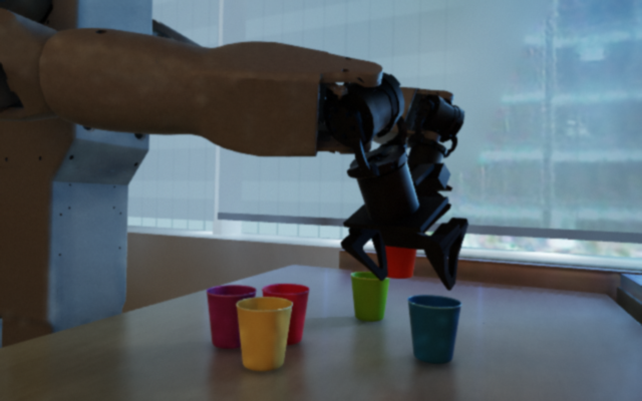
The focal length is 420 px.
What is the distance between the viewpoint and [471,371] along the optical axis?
0.56 meters

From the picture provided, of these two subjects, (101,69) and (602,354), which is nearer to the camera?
(101,69)

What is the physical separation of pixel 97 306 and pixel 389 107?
77.5 cm

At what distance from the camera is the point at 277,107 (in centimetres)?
40.0

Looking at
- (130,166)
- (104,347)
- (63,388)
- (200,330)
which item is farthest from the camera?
(130,166)

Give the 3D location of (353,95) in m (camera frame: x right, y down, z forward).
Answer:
(0.031, -0.099, 0.399)

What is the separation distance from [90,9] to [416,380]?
2.760 ft

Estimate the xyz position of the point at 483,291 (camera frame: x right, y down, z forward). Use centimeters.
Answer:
(41.4, 23.2, 108.3)

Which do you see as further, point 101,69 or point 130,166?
point 130,166

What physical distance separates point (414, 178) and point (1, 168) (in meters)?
0.82

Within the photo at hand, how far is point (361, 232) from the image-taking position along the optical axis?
20.20 inches

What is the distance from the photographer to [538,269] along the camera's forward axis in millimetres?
1151

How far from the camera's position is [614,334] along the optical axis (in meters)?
0.74

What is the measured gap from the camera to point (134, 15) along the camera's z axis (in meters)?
0.88

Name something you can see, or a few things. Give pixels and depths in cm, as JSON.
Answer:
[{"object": "blue plastic cup", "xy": [436, 312], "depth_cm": 57.3}, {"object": "pale yellow plastic cup", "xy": [270, 328], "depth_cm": 53.7}, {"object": "green plastic cup", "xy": [366, 290], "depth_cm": 77.3}]

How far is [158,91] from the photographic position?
15.92 inches

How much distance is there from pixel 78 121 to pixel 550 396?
60.9 cm

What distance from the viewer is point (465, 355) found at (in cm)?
62.3
